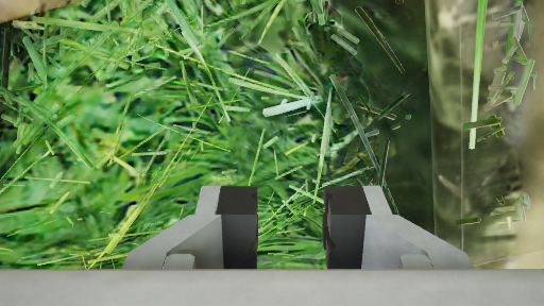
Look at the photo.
Q1. At what distance from the camera does the surface at (x=69, y=18) appear? Use a full sentence.
A1. The distance from the camera to the surface at (x=69, y=18) is 405 millimeters.

Q2. Estimate the true distance between the surface at (x=115, y=35) and the chive stalk located at (x=481, y=9). Use a full sentence.
A2. The distance from the surface at (x=115, y=35) to the chive stalk located at (x=481, y=9) is 286 millimeters.

Q3. how far away is the surface at (x=69, y=18) from the surface at (x=275, y=151)
Reply in plain English.
A3. Straight-line distance, the surface at (x=275, y=151) to the surface at (x=69, y=18): 204 millimeters.

Q4. What distance separates the chive stalk located at (x=481, y=9) from the camera? Use a full sentence.
A4. The chive stalk located at (x=481, y=9) has a depth from the camera of 367 millimeters.

Q5. Estimate the extra distance from the camera to the surface at (x=275, y=151) compared with the surface at (x=26, y=249). Use a full sentence.
A5. The surface at (x=275, y=151) is more remote from the camera than the surface at (x=26, y=249) by 74 millimeters.

Q6. Tell me how far into the scene the surface at (x=86, y=191) sits, measured from the camera. Use a full sentence.
A6. The depth of the surface at (x=86, y=191) is 392 millimeters.

Q7. Find how much deeper the surface at (x=258, y=252) is than the surface at (x=442, y=6) in this image. Use a full sentence.
A7. Measured from the camera, the surface at (x=258, y=252) sits behind the surface at (x=442, y=6) by 122 millimeters.

